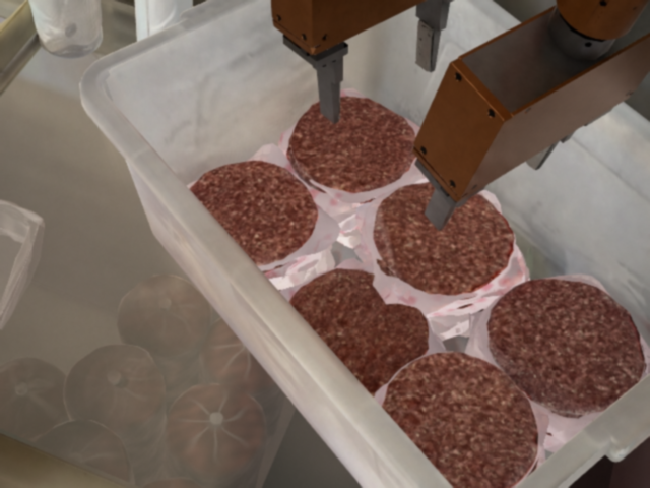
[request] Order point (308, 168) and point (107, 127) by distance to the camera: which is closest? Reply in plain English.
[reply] It's point (107, 127).
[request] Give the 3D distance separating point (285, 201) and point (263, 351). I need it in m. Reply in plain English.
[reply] 0.149 meters or so.
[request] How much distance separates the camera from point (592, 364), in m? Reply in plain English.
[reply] 0.758 meters, roughly.
